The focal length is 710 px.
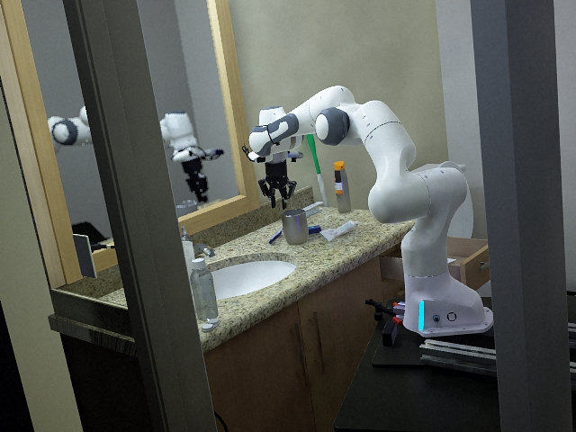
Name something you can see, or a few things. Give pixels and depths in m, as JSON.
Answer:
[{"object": "clear plastic bottle", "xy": [211, 306], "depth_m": 1.862}, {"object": "cup", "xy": [299, 237], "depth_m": 2.398}]

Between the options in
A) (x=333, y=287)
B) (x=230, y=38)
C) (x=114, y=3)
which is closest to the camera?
(x=114, y=3)

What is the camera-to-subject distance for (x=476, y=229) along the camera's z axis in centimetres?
376.1

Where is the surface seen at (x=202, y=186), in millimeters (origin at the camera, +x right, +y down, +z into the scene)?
(-298, -101, 2472)

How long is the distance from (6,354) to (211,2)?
4.306 ft

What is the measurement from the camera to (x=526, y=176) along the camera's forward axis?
0.89 meters

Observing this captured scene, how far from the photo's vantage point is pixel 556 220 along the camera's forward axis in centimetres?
97.5

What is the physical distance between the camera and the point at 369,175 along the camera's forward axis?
10.571 ft

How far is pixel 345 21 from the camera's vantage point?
3.02 m

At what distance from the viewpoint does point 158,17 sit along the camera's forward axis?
7.507ft

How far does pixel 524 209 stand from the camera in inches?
35.15

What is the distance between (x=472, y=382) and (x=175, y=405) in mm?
669

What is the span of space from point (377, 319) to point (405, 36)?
5.911ft

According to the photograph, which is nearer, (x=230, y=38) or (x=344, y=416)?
(x=344, y=416)

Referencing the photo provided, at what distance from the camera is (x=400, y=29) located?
333.0cm

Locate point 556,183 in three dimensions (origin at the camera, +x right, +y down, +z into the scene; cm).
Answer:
(36.4, -4.5, 96.6)

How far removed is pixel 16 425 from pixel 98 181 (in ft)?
2.42

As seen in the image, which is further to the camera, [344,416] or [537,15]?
[344,416]
